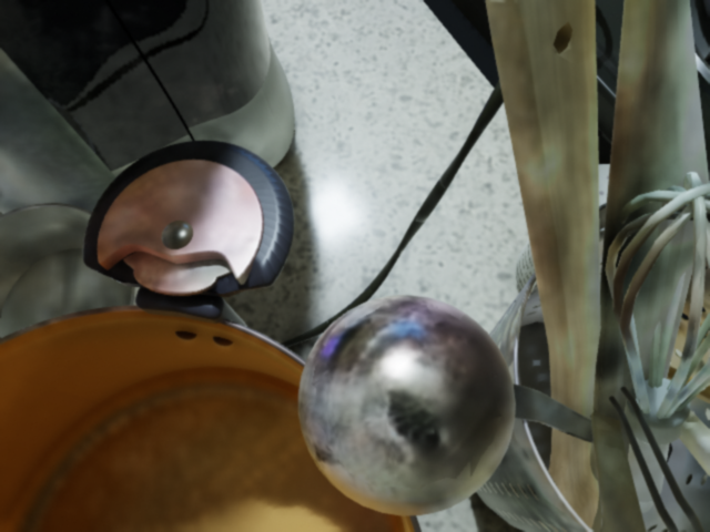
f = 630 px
- Which is more close to camera, the wooden utensil at x=564, y=80 or the whisk at x=657, y=408?
- The wooden utensil.
- Camera distance of pixel x=619, y=82?
- Roughly 157 millimetres.
- Tell me how far it is between the steel ladle at x=415, y=438 and the black power cord at x=487, y=111.
- Roughly 129 millimetres.
- Find the distance between the steel ladle at x=415, y=438 and the camera.
- Roughly 144 millimetres.
- Depth to the black power cord at x=487, y=111, please.
- Roughly 225 millimetres.
- The long flat strip at x=628, y=507 — depth?
- Roughly 186 millimetres.
- The wooden utensil at x=564, y=80 and the whisk at x=657, y=408: distance?
- Roughly 156 millimetres.
